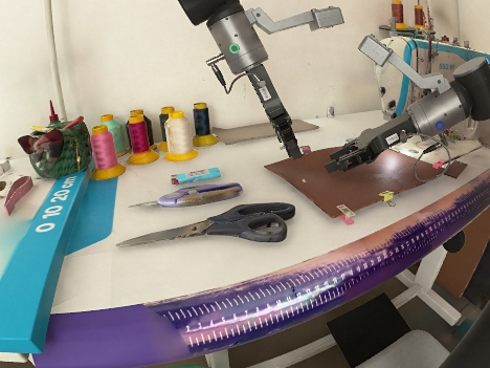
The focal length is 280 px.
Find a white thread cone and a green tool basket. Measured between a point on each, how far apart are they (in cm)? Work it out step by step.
White thread cone: pixel (179, 135), depth ≈ 52.9 cm
Green tool basket: pixel (52, 152), depth ≈ 41.8 cm
Gap across the image ≈ 20.7 cm
Depth gap = 52.9 - 41.8 = 11.1 cm
Distance = sqrt(gap across the image^2 + depth gap^2) = sqrt(20.7^2 + 11.1^2) = 23.5 cm
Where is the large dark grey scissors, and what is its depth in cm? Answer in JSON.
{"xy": [229, 226], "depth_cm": 30.0}
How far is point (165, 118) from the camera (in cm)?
59.0
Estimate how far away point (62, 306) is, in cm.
20.4
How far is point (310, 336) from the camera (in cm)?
83.9
